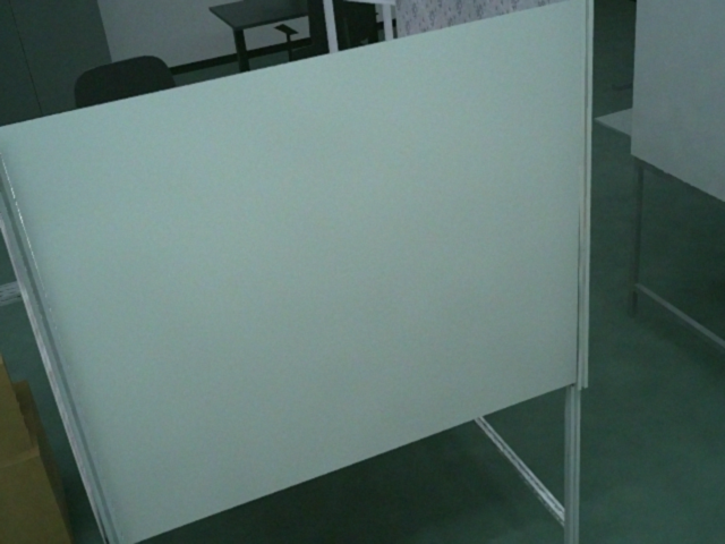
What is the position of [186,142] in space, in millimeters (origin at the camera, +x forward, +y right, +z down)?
(1722, -327, -241)

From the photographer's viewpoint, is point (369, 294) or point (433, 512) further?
point (433, 512)

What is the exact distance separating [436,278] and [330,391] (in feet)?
1.155

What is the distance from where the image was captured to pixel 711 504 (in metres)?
2.953

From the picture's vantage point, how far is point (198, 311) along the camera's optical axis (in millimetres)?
1882

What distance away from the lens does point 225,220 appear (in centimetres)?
182.0

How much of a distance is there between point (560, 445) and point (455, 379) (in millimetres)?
1187

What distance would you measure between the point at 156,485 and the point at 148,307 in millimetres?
441

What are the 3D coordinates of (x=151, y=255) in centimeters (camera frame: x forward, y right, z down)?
(179.1, -40.8, -3.2)

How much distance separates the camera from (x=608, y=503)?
300.4 centimetres

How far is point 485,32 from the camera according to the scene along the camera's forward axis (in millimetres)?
1868

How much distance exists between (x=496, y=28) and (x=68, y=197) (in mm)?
901

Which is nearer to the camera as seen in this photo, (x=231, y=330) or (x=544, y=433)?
(x=231, y=330)

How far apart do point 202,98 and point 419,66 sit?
441 mm

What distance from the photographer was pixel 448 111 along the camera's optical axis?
1911 millimetres

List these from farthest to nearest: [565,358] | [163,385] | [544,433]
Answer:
[544,433], [565,358], [163,385]

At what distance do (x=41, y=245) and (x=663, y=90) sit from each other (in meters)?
2.365

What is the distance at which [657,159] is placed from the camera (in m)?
3.422

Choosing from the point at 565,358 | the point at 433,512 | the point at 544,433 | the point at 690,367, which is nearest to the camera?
the point at 565,358

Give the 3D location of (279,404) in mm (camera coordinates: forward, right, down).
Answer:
(2061, -185, 294)

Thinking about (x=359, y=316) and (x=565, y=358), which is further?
(x=565, y=358)

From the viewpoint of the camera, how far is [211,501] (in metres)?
2.107

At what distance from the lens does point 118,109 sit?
1.649m
